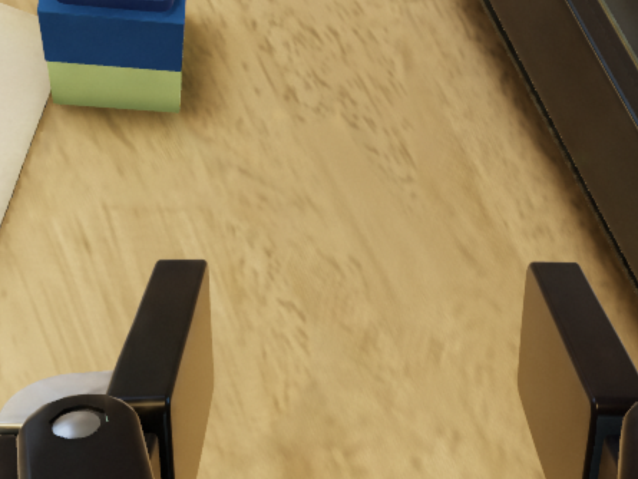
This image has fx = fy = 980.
### Depth to the surface at 423,316, please. Answer in inches.
9.6 inches

### Depth to the surface at 486,237, please. Answer in inches.
10.0 inches

### Depth to the surface at 552,311, please. Answer in inches.
4.8 inches

### Depth to the surface at 284,271, please. Answer in inches.
9.5 inches

### Depth to the surface at 241,93, please. Answer in inches.
10.3 inches

